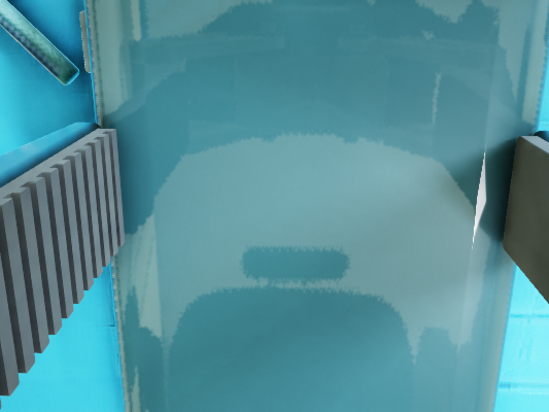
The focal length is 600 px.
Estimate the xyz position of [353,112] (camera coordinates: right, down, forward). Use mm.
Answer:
(13, -15, 99)

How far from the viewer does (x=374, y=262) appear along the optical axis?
0.108 m

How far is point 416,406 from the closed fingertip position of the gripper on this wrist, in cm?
5.0

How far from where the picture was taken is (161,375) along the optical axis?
118 millimetres

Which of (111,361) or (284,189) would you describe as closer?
(284,189)

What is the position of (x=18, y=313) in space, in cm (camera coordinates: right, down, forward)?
(-2.8, 1.2, 6.7)

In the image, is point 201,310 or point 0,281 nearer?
point 0,281

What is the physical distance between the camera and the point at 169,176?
0.342 feet

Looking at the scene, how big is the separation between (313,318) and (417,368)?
0.074 ft

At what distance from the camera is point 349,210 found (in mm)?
105

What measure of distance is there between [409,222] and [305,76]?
0.102ft

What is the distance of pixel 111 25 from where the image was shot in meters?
0.096

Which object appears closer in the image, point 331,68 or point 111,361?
point 331,68

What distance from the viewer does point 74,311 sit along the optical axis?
0.446ft

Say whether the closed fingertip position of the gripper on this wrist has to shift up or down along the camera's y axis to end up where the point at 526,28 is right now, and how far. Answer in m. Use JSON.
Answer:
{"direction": "up", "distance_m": 0.022}

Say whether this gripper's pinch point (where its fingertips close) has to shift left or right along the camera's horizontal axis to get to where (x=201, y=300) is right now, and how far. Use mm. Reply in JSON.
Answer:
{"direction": "left", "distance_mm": 21}

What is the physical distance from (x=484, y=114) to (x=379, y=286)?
0.035 metres

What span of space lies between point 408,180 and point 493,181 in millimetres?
15

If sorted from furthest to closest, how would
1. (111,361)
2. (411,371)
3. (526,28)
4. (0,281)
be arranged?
(111,361), (411,371), (526,28), (0,281)

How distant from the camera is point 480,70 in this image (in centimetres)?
9.6

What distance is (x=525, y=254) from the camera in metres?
0.094

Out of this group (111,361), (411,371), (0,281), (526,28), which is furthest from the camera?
(111,361)

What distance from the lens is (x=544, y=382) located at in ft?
0.451

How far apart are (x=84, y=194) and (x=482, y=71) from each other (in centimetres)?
6.4

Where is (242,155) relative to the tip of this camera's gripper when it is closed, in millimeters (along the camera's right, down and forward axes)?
(-13, -3, -9)

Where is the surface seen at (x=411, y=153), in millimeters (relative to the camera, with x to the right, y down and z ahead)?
(23, -9, 101)
